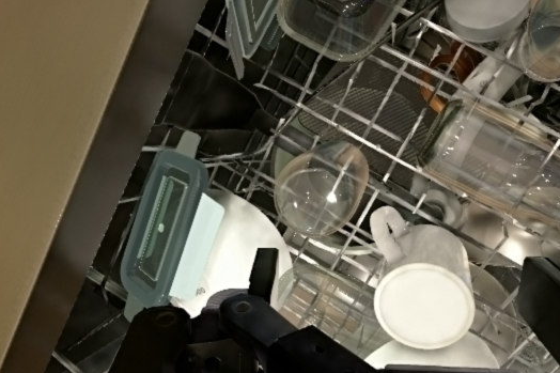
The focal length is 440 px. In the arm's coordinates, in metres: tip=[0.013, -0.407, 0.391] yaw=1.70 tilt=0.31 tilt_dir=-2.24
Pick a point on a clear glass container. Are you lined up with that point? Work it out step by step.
Clear glass container: at (325, 195)
Where the gripper would land: (400, 195)
Error right in the picture ≈ -0.055 m
Error up in the picture ≈ 0.009 m
Picture right, in the arm's axes = (cos(yaw), sin(yaw)) = (cos(1.70), sin(1.70)) = (-0.129, 0.992)
Picture up, in the arm's axes = (-sin(yaw), cos(yaw)) = (-0.992, -0.129)
Move = error right * picture right + error up * picture up = -0.055 * (-0.129, 0.992) + 0.009 * (-0.992, -0.129) = (-0.002, -0.056) m
New position = tip + move = (0.013, -0.407) + (-0.002, -0.056) = (0.011, -0.463) m
Distance to move = sqrt((-0.002)^2 + (-0.056)^2) = 0.056 m
Lined up (within 0.02 m)? 0.056 >= 0.02, so no
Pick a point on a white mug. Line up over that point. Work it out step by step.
White mug: at (418, 273)
Where the gripper would land: (400, 195)
Error right in the picture ≈ 0.019 m
Error up in the picture ≈ -0.055 m
Picture right, in the arm's axes = (cos(yaw), sin(yaw)) = (cos(1.70), sin(1.70)) = (-0.129, 0.992)
Picture up, in the arm's axes = (-sin(yaw), cos(yaw)) = (-0.992, -0.129)
Move = error right * picture right + error up * picture up = 0.019 * (-0.129, 0.992) + (-0.055) * (-0.992, -0.129) = (0.052, 0.026) m
New position = tip + move = (0.013, -0.407) + (0.052, 0.026) = (0.065, -0.381) m
Distance to move = sqrt(0.052^2 + 0.026^2) = 0.058 m
Lined up already (within 0.02 m)? 0.058 >= 0.02, so no
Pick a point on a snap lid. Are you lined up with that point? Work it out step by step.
Snap lid: at (151, 268)
Where the gripper would land: (400, 195)
Error right in the picture ≈ -0.224 m
Error up in the picture ≈ -0.070 m
Picture right, in the arm's axes = (cos(yaw), sin(yaw)) = (cos(1.70), sin(1.70)) = (-0.129, 0.992)
Picture up, in the arm's axes = (-sin(yaw), cos(yaw)) = (-0.992, -0.129)
Move = error right * picture right + error up * picture up = -0.224 * (-0.129, 0.992) + (-0.070) * (-0.992, -0.129) = (0.098, -0.213) m
New position = tip + move = (0.013, -0.407) + (0.098, -0.213) = (0.111, -0.620) m
Distance to move = sqrt(0.098^2 + (-0.213)^2) = 0.234 m
Lined up (within 0.02 m)? 0.234 >= 0.02, so no
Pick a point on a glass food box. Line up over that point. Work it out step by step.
Glass food box: at (338, 28)
Where the gripper would land: (400, 195)
Error right in the picture ≈ -0.060 m
Error up in the picture ≈ 0.149 m
Picture right, in the arm's axes = (cos(yaw), sin(yaw)) = (cos(1.70), sin(1.70)) = (-0.129, 0.992)
Picture up, in the arm's axes = (-sin(yaw), cos(yaw)) = (-0.992, -0.129)
Move = error right * picture right + error up * picture up = -0.060 * (-0.129, 0.992) + 0.149 * (-0.992, -0.129) = (-0.140, -0.079) m
New position = tip + move = (0.013, -0.407) + (-0.140, -0.079) = (-0.127, -0.486) m
Distance to move = sqrt((-0.140)^2 + (-0.079)^2) = 0.161 m
Lined up already (within 0.02 m)? 0.161 >= 0.02, so no
